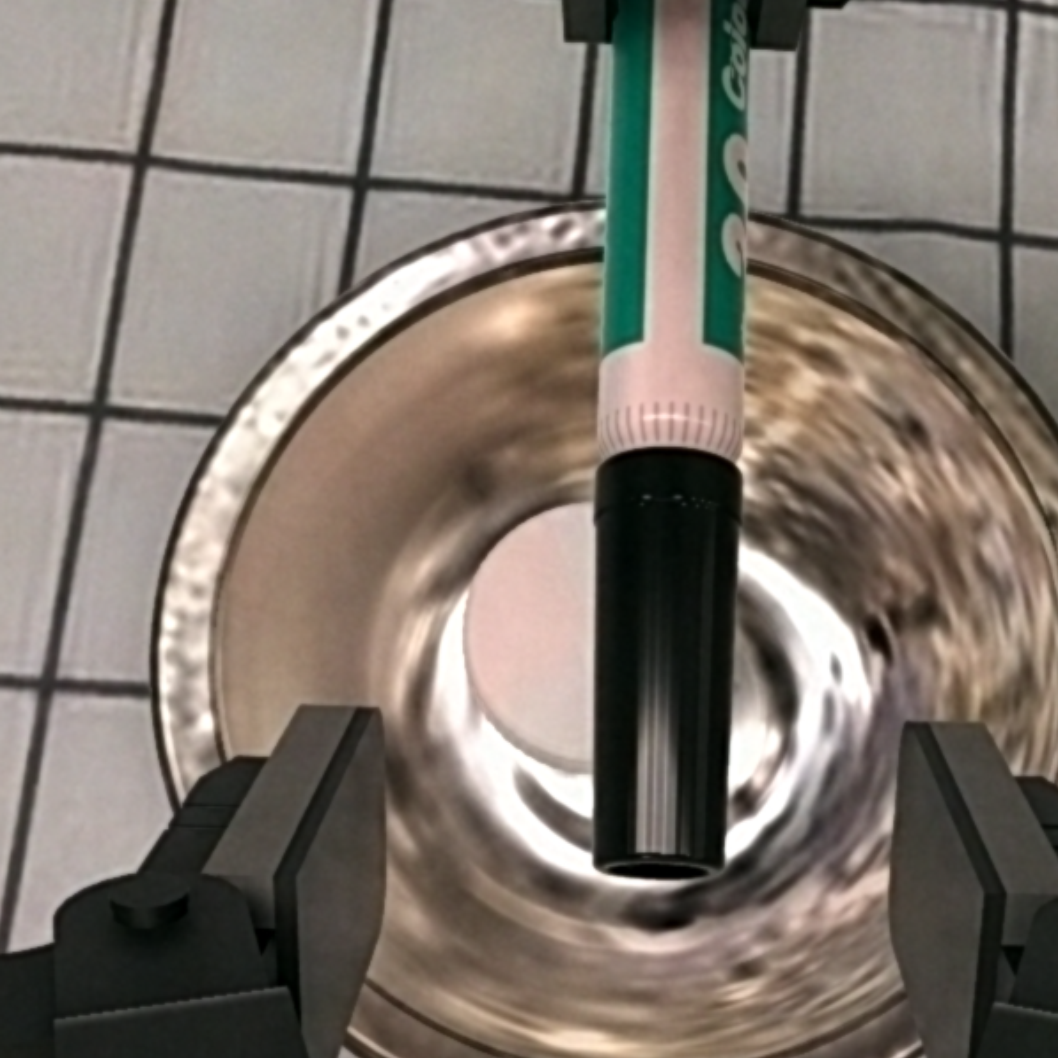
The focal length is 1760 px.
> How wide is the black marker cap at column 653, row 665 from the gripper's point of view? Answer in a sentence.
The breadth of the black marker cap at column 653, row 665 is about 1.5 cm.
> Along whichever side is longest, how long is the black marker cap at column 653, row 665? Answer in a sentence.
In real life, the black marker cap at column 653, row 665 is about 4.6 cm long.
